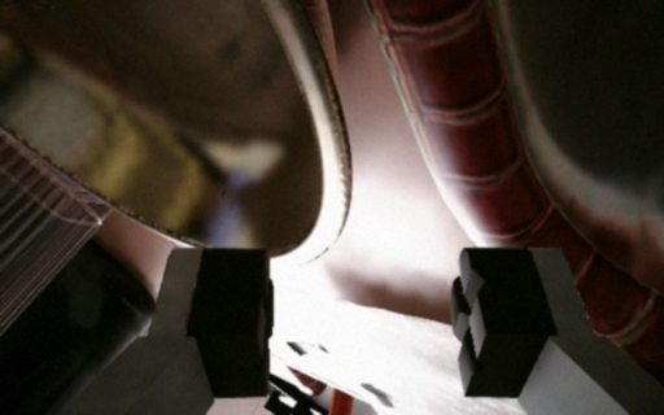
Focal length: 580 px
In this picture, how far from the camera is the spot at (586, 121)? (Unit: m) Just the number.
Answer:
0.149
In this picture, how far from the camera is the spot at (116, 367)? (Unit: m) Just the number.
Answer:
0.072
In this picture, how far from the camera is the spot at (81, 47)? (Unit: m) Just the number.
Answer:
0.181
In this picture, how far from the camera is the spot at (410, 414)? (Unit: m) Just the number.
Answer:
0.286
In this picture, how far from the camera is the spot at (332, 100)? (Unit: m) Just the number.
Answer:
0.081
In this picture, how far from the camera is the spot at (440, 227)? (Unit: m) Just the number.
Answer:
0.156
